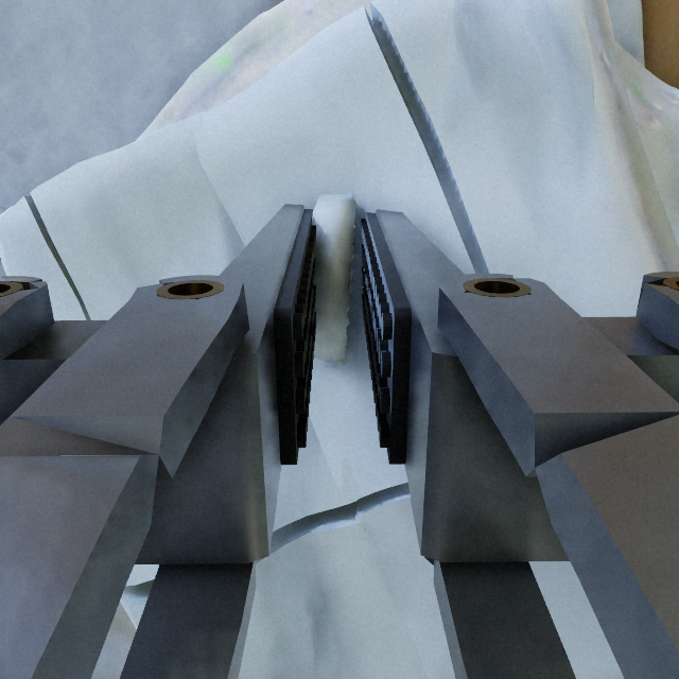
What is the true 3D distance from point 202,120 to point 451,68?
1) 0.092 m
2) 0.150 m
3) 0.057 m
3) 0.057 m
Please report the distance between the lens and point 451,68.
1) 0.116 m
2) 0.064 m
1) 0.116 m
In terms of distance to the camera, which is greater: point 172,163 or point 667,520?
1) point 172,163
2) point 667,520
1) point 172,163
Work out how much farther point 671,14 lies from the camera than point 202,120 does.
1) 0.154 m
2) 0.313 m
1) 0.154 m
